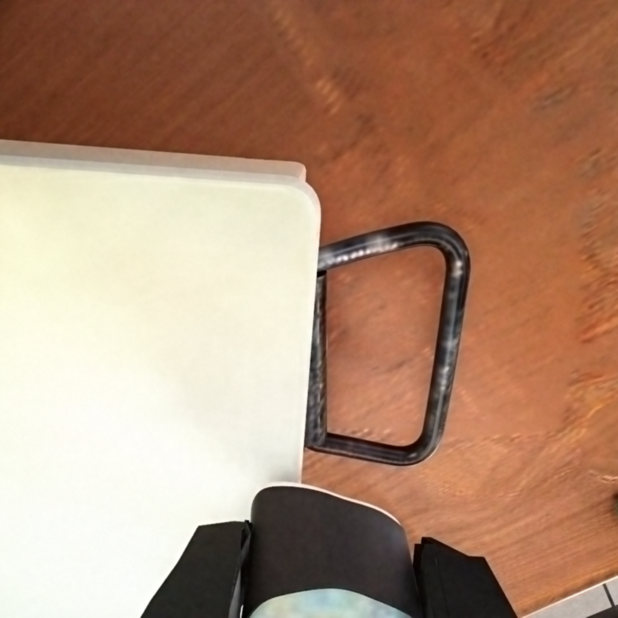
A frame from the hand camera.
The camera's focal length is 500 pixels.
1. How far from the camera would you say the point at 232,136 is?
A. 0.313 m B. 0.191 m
B
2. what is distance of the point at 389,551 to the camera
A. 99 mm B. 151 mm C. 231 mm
A
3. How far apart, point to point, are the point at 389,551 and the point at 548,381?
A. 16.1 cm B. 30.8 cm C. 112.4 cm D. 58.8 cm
A
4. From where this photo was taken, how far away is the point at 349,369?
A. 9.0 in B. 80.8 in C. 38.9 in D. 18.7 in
A
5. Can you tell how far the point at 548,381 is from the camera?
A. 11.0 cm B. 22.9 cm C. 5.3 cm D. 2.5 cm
B
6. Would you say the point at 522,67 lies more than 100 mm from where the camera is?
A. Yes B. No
A
